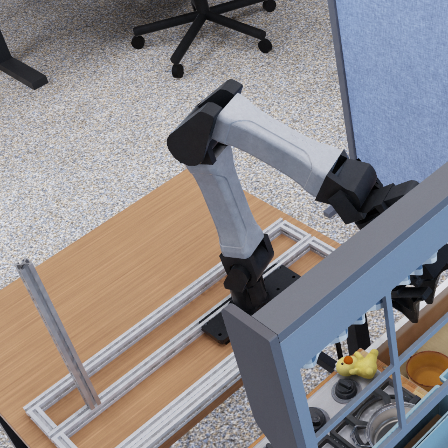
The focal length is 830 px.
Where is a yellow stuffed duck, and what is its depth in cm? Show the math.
Pixel: (365, 369)
Opposite edges: (337, 361), (376, 364)
Apparent size = √((376 - 337)² + (364 - 361)²) = 39 px
Real size ≈ 6.2 cm
Distance from the camera = focal length · real size / apparent size = 830 · 6.2 / 39 = 131.9 cm
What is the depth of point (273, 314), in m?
0.762
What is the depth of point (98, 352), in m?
1.459
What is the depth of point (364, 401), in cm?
128.7
